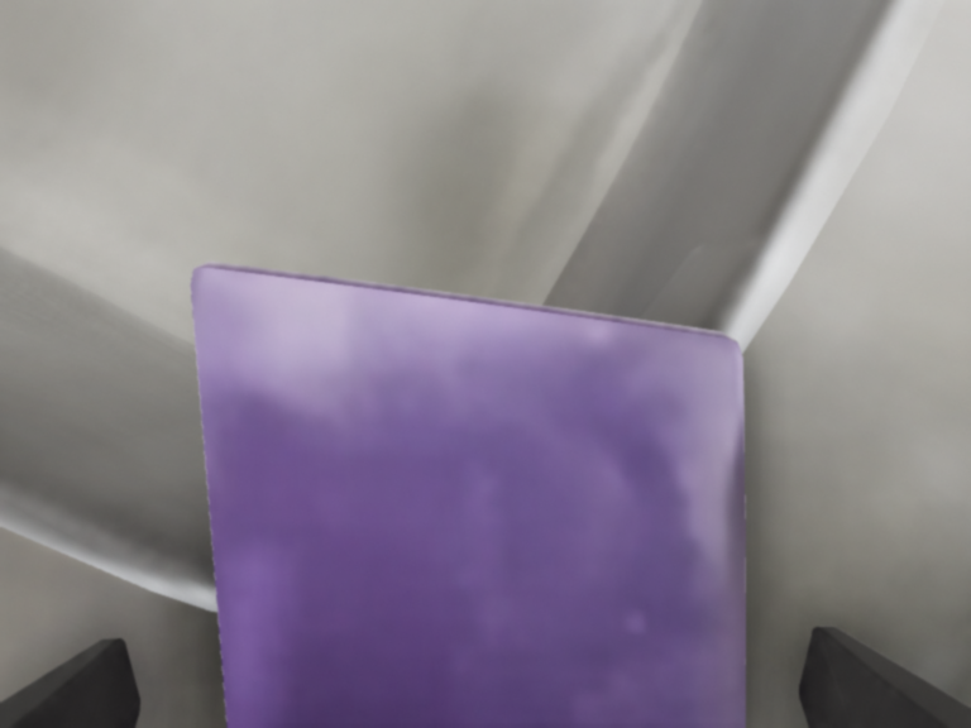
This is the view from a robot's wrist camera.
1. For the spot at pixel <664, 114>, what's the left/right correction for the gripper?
5.5 cm right
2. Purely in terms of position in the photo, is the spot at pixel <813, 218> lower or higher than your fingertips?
higher
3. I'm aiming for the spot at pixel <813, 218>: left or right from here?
right
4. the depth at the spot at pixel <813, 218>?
11.7 cm
